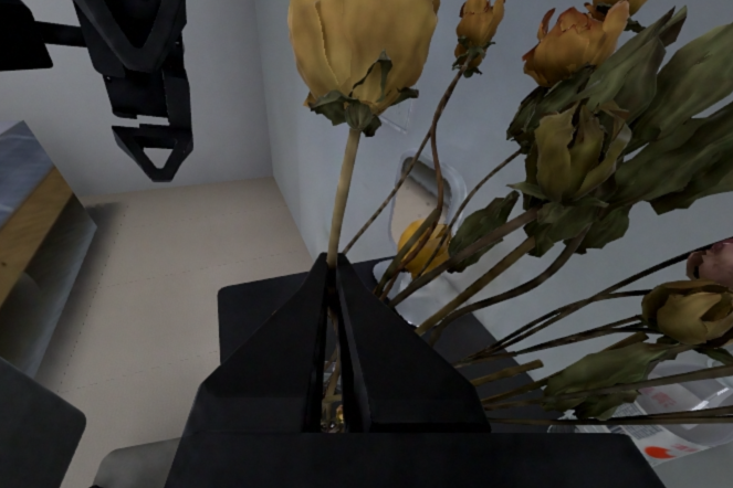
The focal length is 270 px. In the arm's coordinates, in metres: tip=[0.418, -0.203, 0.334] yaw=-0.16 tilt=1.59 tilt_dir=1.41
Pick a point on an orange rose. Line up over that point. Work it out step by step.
Orange rose: at (483, 30)
Where the gripper would land: (321, 456)
Error right in the image ≈ 0.052 m
Error up in the image ≈ 0.040 m
Image right, in the arm's axes = (cos(yaw), sin(yaw)) = (cos(-0.16), sin(-0.16)) = (0.987, -0.159)
Image up, in the arm's axes = (-sin(yaw), cos(yaw)) = (0.159, 0.987)
Move = error right × image right + error up × image up = 0.052 × (0.987, -0.159) + 0.040 × (0.159, 0.987) = (0.058, 0.031) m
New position = tip + move = (0.418, -0.203) + (0.058, 0.031) = (0.476, -0.172) m
Distance to move = √(0.058² + 0.031²) = 0.066 m
Lined up before moving (within 0.02 m)? 0.066 ≥ 0.02, so no
